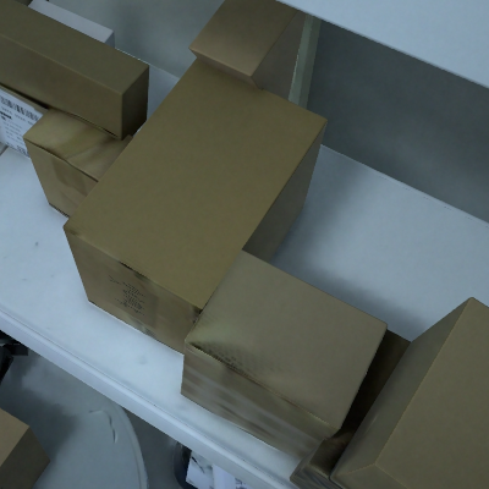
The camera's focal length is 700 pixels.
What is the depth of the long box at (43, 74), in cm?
77.4
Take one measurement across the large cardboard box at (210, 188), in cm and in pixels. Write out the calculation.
Real size: about 29.3 cm
Edges: (110, 314), (282, 98)
Apparent size = sqrt((282 - 110)^2 + (314 - 98)^2) = 276 px
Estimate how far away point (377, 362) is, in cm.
63.8
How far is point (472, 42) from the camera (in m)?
0.245
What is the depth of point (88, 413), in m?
1.241
